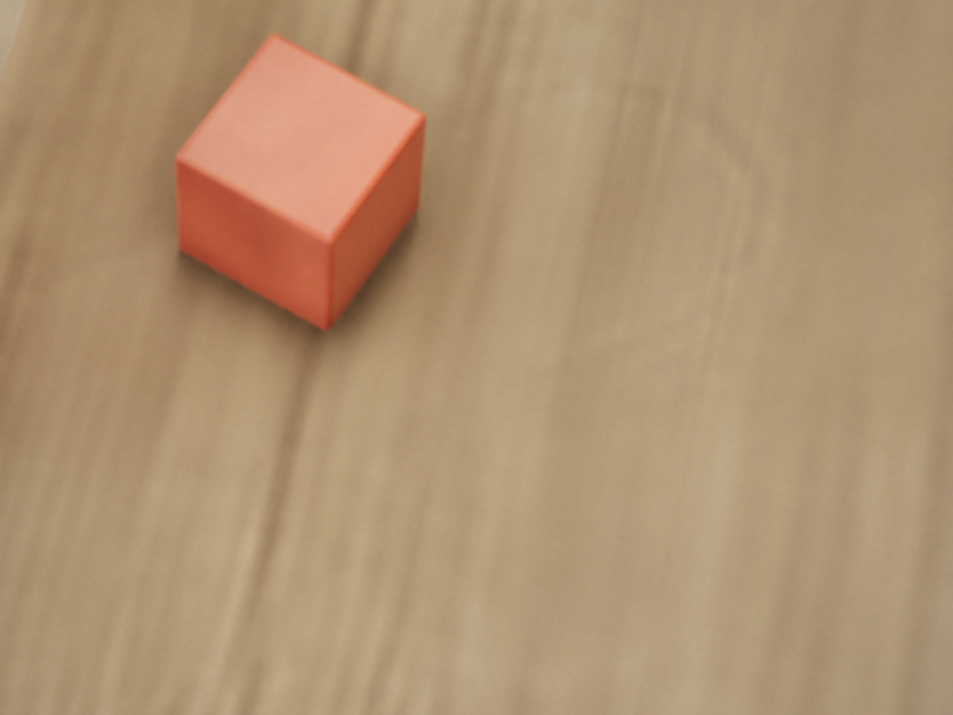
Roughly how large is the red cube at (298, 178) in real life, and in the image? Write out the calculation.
Actual span ≈ 3.8 cm
Edge pixels: (241, 282), (355, 76)
Apparent span = √((355 − 241)² + (282 − 76)²) = 235 px
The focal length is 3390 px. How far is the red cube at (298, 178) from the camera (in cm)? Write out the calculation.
Depth = focal length × actual span ÷ apparent span = 3390 × 3.8 ÷ 235 = 54.8 cm
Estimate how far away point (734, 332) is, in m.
0.546
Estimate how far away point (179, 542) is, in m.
0.522
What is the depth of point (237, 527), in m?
0.524
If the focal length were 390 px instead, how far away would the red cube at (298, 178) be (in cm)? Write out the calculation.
Depth = focal length × actual span ÷ apparent span = 390 × 3.8 ÷ 235 = 6.3 cm
